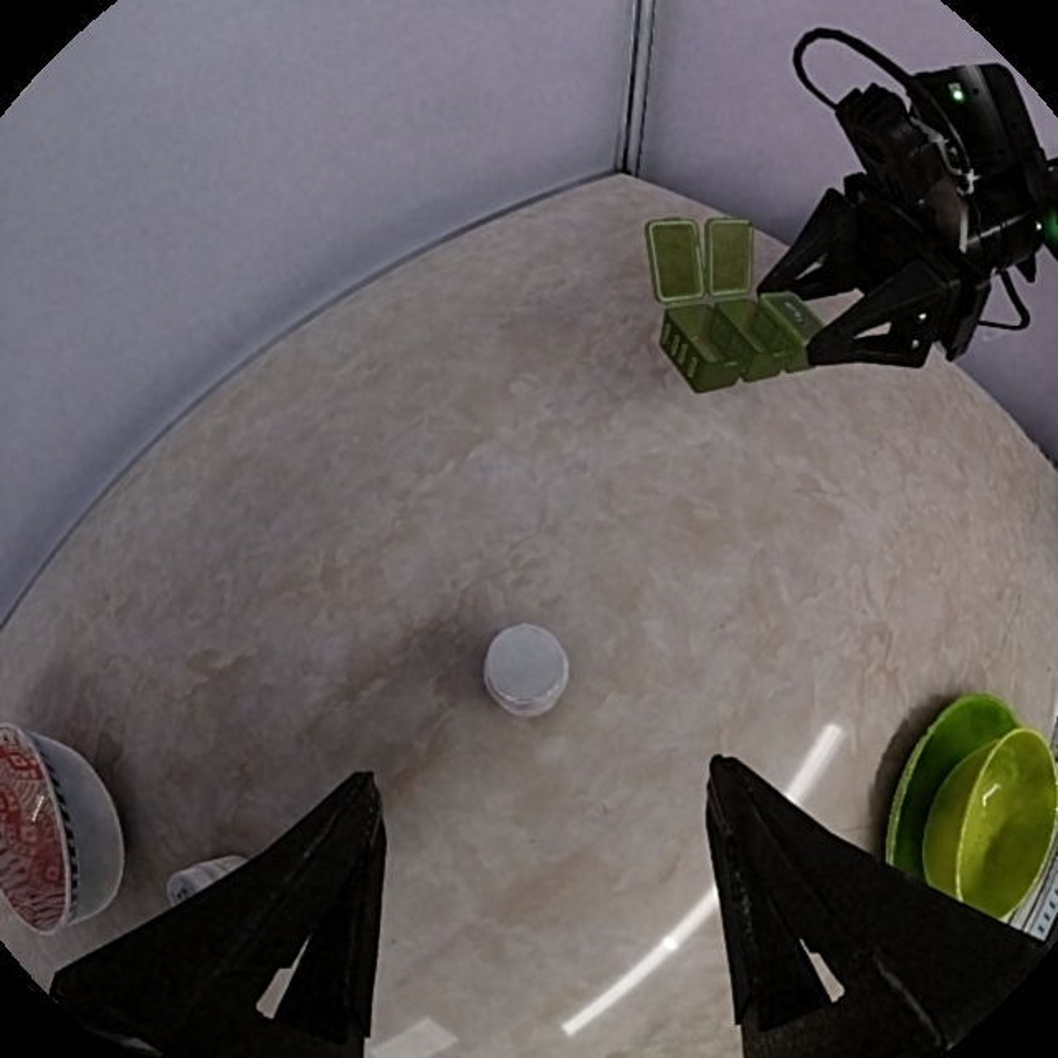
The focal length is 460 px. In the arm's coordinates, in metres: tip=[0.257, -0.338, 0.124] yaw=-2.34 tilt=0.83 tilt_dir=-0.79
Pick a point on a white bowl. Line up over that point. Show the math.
White bowl: at (108, 825)
Spot straight below the gripper: (541, 766)
Error right in the image: about -0.234 m
Error up in the image: about -0.062 m
Image right, in the arm's axes = (cos(yaw), sin(yaw)) = (cos(-2.34), sin(-2.34)) = (-0.696, -0.718)
Image up, in the arm's axes = (-sin(yaw), cos(yaw)) = (0.718, -0.696)
Move = error right * image right + error up * image up = -0.234 * (-0.696, -0.718) + (-0.062) * (0.718, -0.696) = (0.118, 0.211) m
New position = tip + move = (0.257, -0.338) + (0.118, 0.211) = (0.375, -0.127) m
Length of the move = sqrt(0.118^2 + 0.211^2) = 0.242 m
Lined up already (within 0.02 m)? 0.242 >= 0.02, so no
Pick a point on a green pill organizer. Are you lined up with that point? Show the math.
Green pill organizer: at (749, 338)
Spot straight below the gripper: (541, 766)
Error right in the image: about 0.119 m
Error up in the image: about 0.192 m
Image right, in the arm's axes = (cos(yaw), sin(yaw)) = (cos(-2.34), sin(-2.34)) = (-0.696, -0.718)
Image up, in the arm's axes = (-sin(yaw), cos(yaw)) = (0.718, -0.696)
Move = error right * image right + error up * image up = 0.119 * (-0.696, -0.718) + 0.192 * (0.718, -0.696) = (0.055, -0.219) m
New position = tip + move = (0.257, -0.338) + (0.055, -0.219) = (0.312, -0.557) m
Length of the move = sqrt(0.055^2 + (-0.219)^2) = 0.226 m
Lined up (within 0.02 m)? 0.226 >= 0.02, so no
